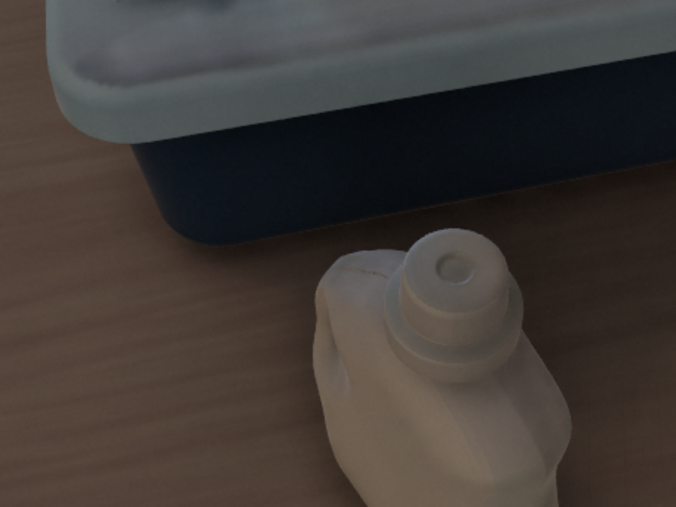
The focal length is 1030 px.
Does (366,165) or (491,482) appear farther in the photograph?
(366,165)

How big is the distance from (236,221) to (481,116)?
0.204 feet

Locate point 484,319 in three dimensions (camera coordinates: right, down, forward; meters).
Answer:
(0.019, 0.009, 0.134)

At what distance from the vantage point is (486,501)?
149 millimetres

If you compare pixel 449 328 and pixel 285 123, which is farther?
pixel 285 123

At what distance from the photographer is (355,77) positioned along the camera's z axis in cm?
17.9

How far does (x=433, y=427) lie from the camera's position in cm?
14.5

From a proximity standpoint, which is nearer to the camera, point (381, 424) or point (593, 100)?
point (381, 424)

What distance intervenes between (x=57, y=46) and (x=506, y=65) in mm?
80

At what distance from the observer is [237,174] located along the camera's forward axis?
226 mm

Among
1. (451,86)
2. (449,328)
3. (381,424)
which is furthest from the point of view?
(451,86)

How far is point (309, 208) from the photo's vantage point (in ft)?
0.796

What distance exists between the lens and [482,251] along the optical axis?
0.448ft

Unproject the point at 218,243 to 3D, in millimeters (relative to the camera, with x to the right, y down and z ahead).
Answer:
(-29, -2, 249)

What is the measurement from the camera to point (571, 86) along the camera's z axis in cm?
22.2

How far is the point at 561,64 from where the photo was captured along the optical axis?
0.608 ft

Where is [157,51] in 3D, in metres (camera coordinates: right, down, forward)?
(-0.032, -0.035, 0.178)

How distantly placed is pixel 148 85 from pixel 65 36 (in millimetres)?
20

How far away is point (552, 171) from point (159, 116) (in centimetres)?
11.0

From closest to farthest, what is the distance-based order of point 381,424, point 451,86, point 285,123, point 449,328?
point 449,328 < point 381,424 < point 451,86 < point 285,123

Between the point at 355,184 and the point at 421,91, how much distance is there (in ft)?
0.185

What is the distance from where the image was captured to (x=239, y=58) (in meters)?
0.176

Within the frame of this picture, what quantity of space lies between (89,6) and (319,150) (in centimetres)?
6.1
